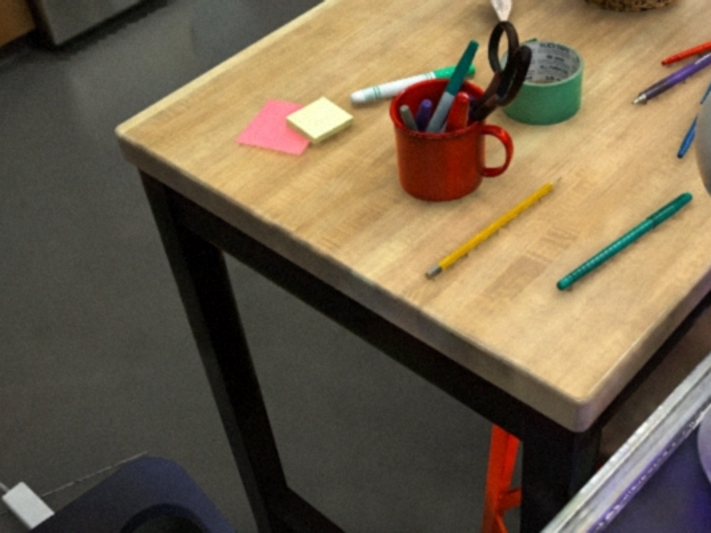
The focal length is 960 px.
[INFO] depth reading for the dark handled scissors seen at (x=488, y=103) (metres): 0.81
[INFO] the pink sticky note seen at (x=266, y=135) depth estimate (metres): 0.99
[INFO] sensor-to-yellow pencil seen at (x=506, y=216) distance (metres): 0.85
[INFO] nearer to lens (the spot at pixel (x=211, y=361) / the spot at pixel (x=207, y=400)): spot at pixel (x=211, y=361)
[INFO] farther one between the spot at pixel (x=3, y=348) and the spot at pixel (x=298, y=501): spot at pixel (x=3, y=348)
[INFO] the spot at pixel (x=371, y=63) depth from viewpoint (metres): 1.07
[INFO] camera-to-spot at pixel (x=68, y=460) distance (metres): 1.94
